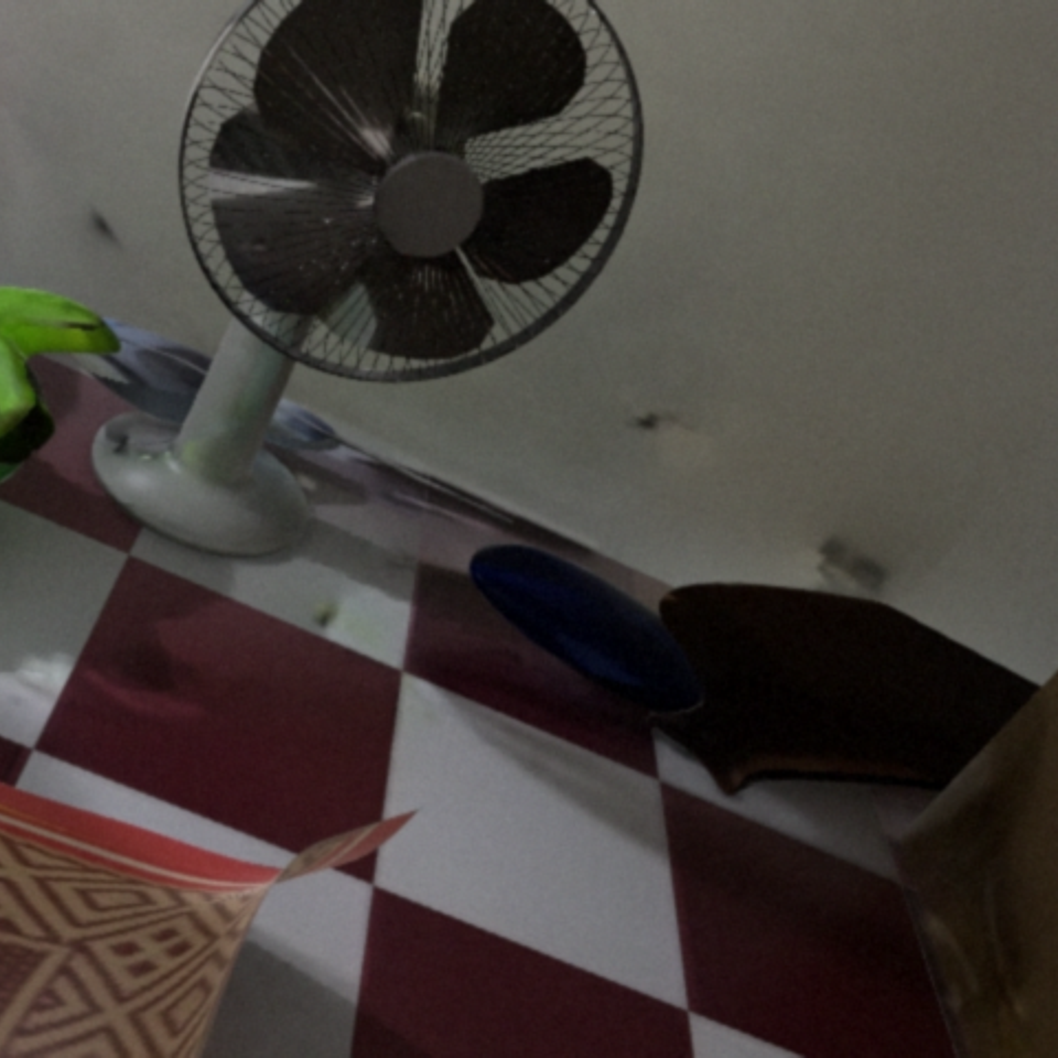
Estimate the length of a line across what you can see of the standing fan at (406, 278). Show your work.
Physical span ≈ 38.9 cm
Edge pixels: (183, 218), (557, 320)
Span in the image = √((557 - 183)² + (320 - 218)²) = 388 px
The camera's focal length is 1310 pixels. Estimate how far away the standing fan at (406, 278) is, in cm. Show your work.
Depth = focal length × physical span / span in the image = 1310 × 38.9 / 388 = 131.3 cm
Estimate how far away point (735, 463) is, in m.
1.727
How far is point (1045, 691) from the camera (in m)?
1.426
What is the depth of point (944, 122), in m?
1.484
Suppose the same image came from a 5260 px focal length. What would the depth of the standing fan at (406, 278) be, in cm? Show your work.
Depth = focal length × physical span / span in the image = 5260 × 38.9 / 388 = 527.4 cm
